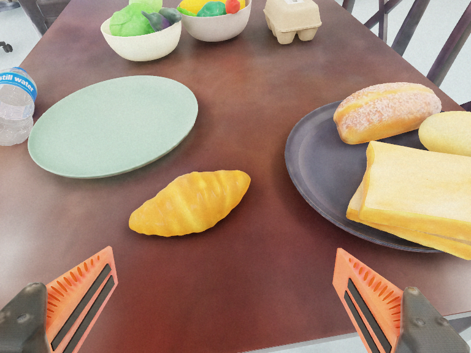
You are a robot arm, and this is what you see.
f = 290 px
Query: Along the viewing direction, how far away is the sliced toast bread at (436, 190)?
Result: 0.284 metres
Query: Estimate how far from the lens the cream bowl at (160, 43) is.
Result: 0.598 metres
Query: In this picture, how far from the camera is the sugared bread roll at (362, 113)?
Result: 0.375 metres
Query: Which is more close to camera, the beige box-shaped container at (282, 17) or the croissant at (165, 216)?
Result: the croissant
